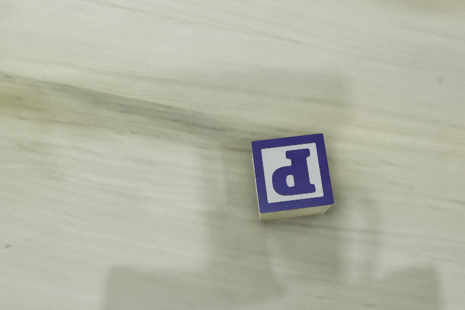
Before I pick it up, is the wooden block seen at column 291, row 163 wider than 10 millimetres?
yes
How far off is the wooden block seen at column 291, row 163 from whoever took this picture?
168 millimetres
